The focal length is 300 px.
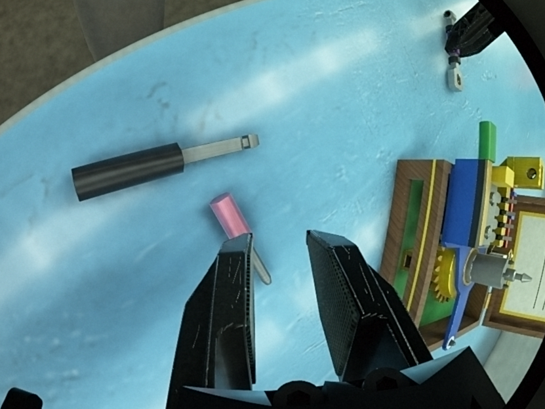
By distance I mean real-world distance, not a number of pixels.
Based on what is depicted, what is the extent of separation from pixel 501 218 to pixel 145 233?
249mm

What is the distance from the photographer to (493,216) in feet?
0.591

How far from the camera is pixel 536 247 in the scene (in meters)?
0.239

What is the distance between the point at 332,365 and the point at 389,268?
3.46 inches

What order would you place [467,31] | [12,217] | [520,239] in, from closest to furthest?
1. [12,217]
2. [467,31]
3. [520,239]

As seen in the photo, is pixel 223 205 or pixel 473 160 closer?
pixel 223 205

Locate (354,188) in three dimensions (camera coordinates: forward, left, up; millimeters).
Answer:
(199, -55, 11)

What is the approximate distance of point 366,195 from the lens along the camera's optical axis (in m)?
0.205

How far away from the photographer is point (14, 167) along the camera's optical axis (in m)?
0.100

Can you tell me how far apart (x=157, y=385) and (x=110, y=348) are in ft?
0.120

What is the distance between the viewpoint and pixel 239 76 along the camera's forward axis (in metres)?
0.150

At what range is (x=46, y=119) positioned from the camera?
0.106 meters

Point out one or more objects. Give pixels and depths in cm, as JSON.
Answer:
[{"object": "grey cylinder", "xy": [479, 272], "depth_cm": 19.8}]

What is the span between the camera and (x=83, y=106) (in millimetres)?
114

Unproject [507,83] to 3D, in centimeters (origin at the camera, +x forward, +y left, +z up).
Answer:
(37.0, -39.7, 19.8)

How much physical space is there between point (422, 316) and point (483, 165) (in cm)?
15.3

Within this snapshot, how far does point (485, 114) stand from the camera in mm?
313
